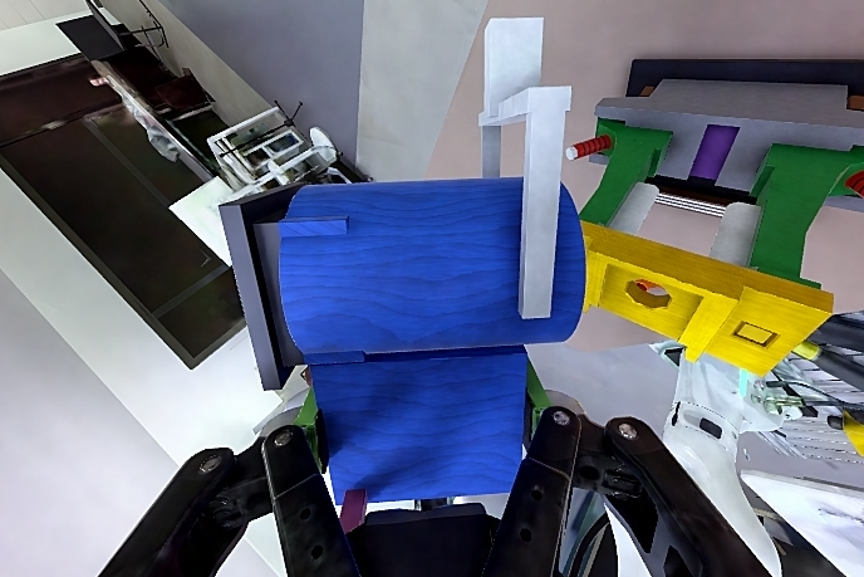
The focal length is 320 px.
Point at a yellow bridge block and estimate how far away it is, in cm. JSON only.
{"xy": [707, 317], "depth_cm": 17.9}
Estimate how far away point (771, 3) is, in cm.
28.3
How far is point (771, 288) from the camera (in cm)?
16.3
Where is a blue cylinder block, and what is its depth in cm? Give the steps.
Pixel: (437, 314)
Endpoints: (246, 319), (582, 234)
Size in the image = √((582 - 246)² + (319 - 234)²) = 347 px
Actual size ≈ 10.1 cm
Distance = focal length × actual size / size in the image = 320 × 10.1 / 347 = 9.3 cm
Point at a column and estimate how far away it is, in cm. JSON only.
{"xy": [634, 155], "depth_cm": 29.8}
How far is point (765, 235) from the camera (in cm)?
20.8
